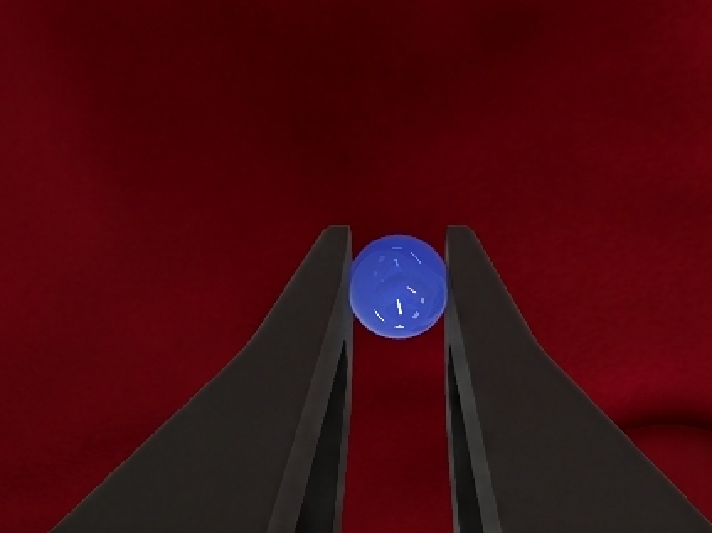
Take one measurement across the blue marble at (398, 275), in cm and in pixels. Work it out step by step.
Real size ≈ 1.3 cm
Edges: (398, 235), (398, 337)
Size in the image = 337 - 235 = 102 px
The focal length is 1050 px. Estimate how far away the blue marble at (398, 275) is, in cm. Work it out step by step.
Distance from the camera = focal length × real size / size in the image = 1050 × 1.3 / 102 = 13.4 cm
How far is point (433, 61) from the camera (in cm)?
18.2
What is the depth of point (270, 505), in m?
0.081
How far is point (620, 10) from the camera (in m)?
0.174
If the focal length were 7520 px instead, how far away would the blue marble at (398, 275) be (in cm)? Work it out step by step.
Distance from the camera = focal length × real size / size in the image = 7520 × 1.3 / 102 = 95.8 cm
